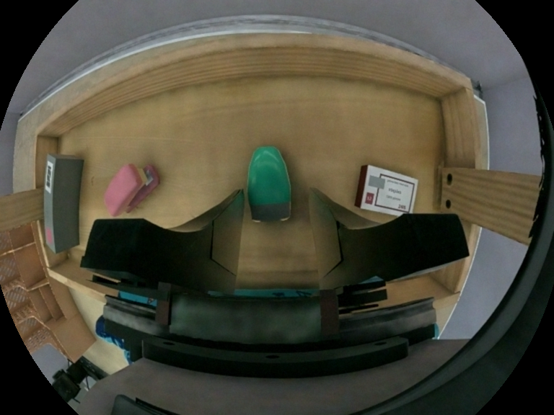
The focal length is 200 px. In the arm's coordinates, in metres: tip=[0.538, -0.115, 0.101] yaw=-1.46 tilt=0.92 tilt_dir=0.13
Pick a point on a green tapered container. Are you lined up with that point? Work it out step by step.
Green tapered container: pixel (269, 163)
Going straight down, the gripper lands at: (277, 185)
Offset right in the picture ≈ -0.005 m
Offset up in the picture ≈ 0.017 m
Picture right, in the arm's axes = (cos(yaw), sin(yaw)) = (cos(-1.46), sin(-1.46)) = (0.111, -0.994)
Picture up, in the arm's axes = (-sin(yaw), cos(yaw)) = (0.994, 0.111)
Move = offset right * picture right + offset up * picture up = -0.005 * (0.111, -0.994) + 0.017 * (0.994, 0.111) = (0.016, 0.007) m
New position = tip + move = (0.538, -0.115) + (0.016, 0.007) = (0.554, -0.108) m
Length of the move = sqrt(0.016^2 + 0.007^2) = 0.017 m
Lined up (within 0.02 m)? 0.017 < 0.02, so yes
